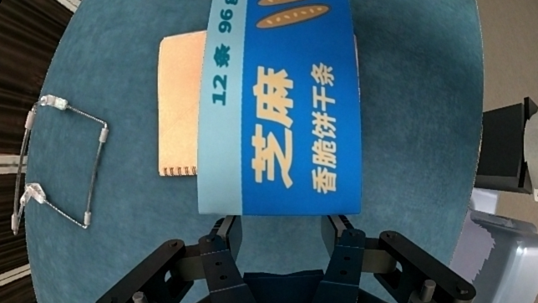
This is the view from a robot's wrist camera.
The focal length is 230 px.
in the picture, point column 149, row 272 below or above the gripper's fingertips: below
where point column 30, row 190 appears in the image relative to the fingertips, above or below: above
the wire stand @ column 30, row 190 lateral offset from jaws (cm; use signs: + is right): -38.1
